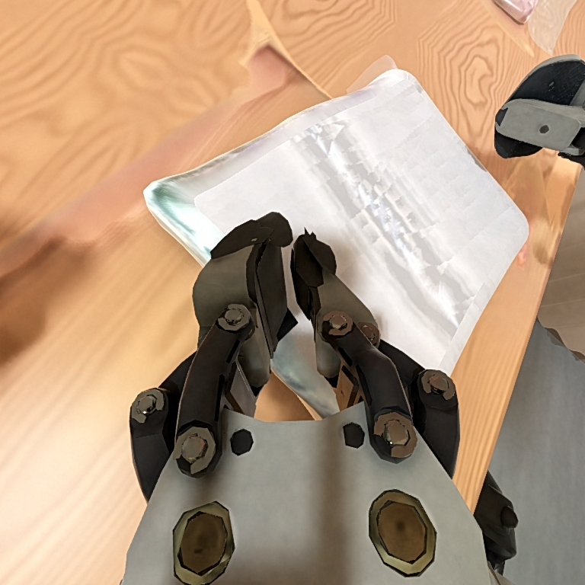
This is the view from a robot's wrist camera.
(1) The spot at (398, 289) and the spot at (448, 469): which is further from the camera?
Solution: The spot at (398, 289).
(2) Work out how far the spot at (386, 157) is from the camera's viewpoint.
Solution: 0.227 m.
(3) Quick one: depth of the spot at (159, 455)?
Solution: 0.071 m.
